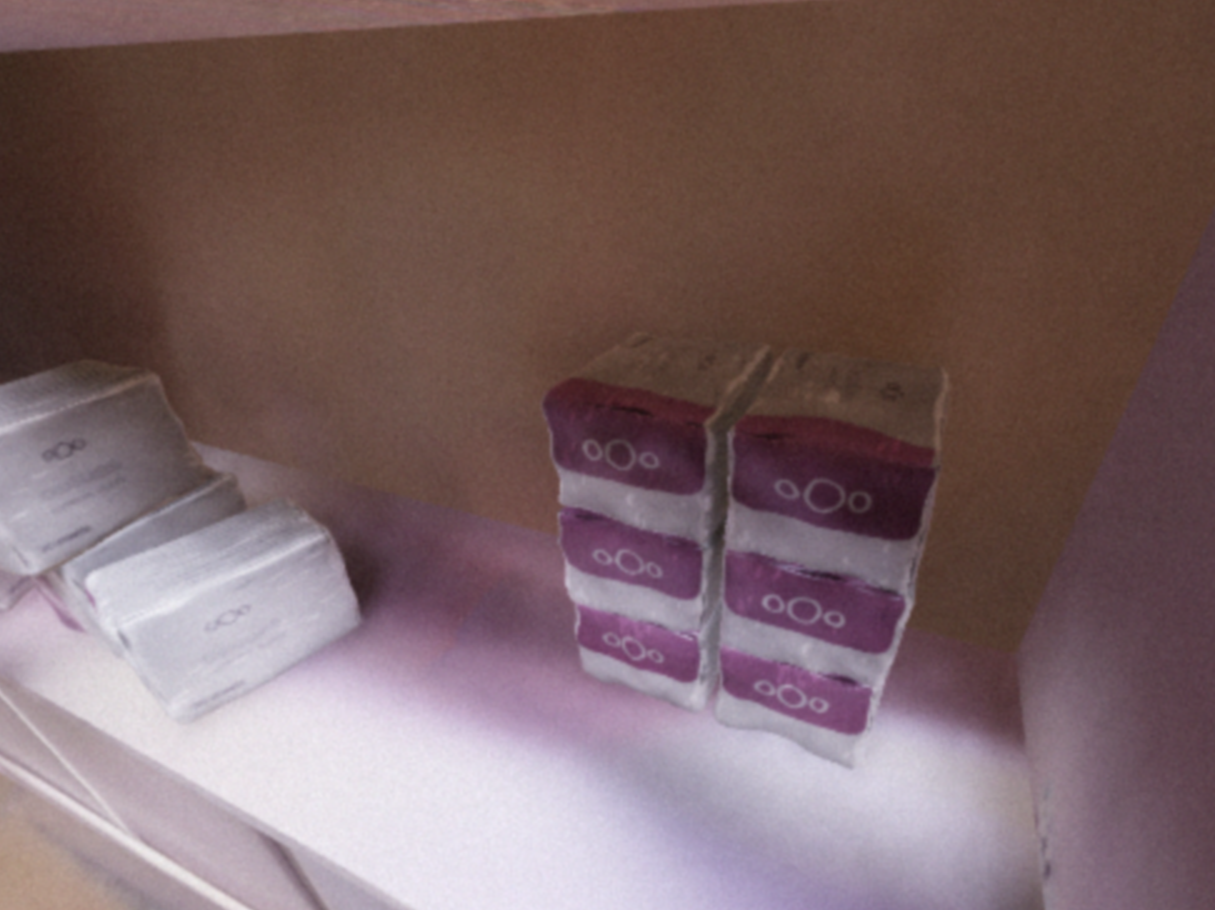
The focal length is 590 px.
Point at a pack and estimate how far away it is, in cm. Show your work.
Location: (28, 506)
Edges: (12, 383), (71, 559)
Size in the image = sqrt((71 - 12)^2 + (559 - 383)^2) = 186 px
Actual size: about 9.9 cm
Distance from the camera = focal length * actual size / size in the image = 590 * 9.9 / 186 = 31.4 cm
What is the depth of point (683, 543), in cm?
26.1
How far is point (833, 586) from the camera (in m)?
0.239
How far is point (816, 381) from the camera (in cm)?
25.7
